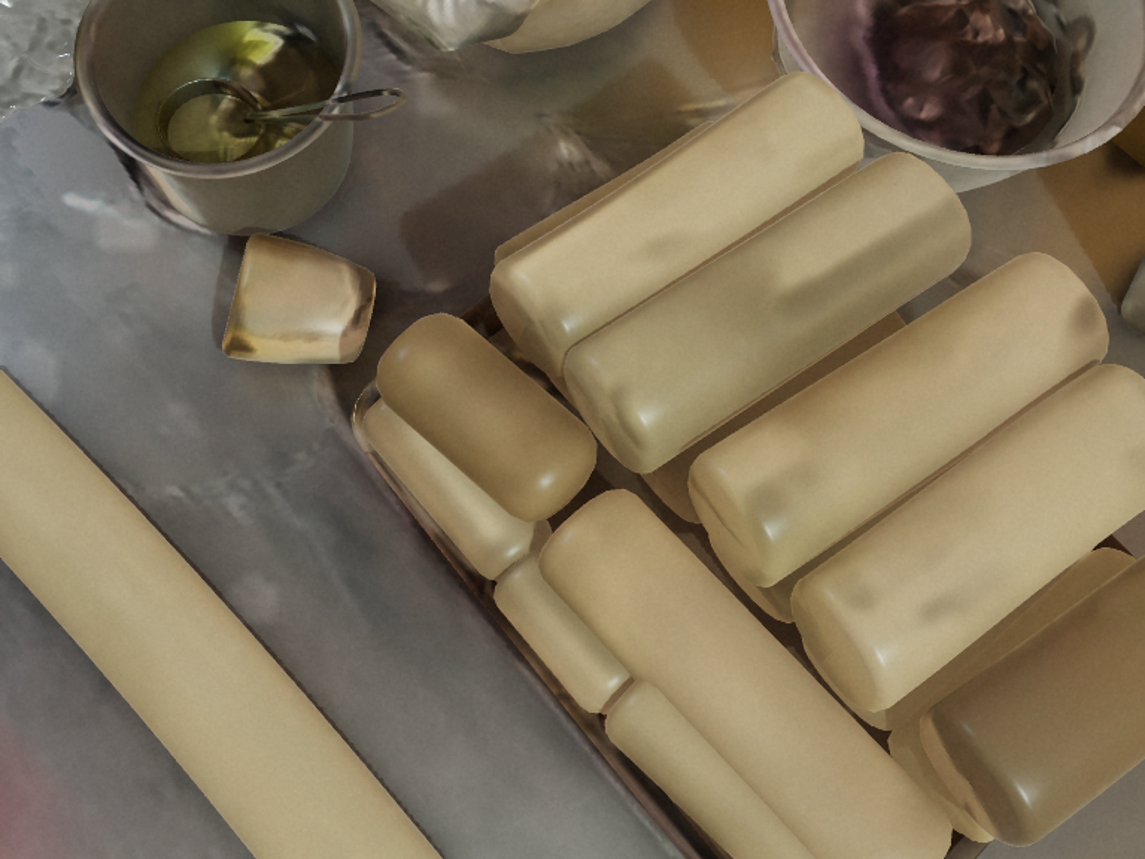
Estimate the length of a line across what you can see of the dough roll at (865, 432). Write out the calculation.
Physical size ≈ 17.3 cm
Endpoints: (710, 536), (1086, 286)
Apparent size = √((1086 - 710)² + (536 - 286)²) = 452 px
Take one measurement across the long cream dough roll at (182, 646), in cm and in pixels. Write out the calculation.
Physical size ≈ 5.3 cm
Endpoints: (123, 697), (228, 608)
Apparent size = √((228 - 123)² + (697 - 608)²) = 138 px
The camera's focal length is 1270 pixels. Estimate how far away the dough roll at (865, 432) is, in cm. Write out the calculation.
Distance from the camera = focal length × physical size / apparent size = 1270 × 17.3 / 452 = 48.6 cm
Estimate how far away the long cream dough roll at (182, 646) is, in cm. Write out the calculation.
Distance from the camera = focal length × physical size / apparent size = 1270 × 5.3 / 138 = 48.8 cm
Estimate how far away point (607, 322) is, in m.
0.482
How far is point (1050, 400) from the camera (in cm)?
47.4
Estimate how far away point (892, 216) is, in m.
0.491
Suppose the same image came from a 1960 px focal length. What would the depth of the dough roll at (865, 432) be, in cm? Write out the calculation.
Distance from the camera = focal length × physical size / apparent size = 1960 × 17.3 / 452 = 75.0 cm
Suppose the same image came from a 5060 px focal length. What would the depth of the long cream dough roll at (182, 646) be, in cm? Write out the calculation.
Distance from the camera = focal length × physical size / apparent size = 5060 × 5.3 / 138 = 194.3 cm
